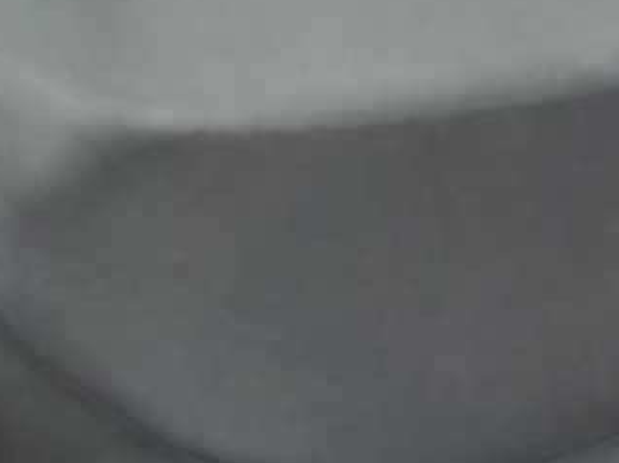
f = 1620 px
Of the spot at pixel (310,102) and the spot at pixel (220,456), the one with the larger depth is the spot at pixel (220,456).
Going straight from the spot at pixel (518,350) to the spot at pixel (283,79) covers 3 centimeters.
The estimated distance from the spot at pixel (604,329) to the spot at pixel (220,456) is 3 centimeters.
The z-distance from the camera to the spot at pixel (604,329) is 11 centimeters.
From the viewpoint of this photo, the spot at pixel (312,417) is 11 centimeters away.
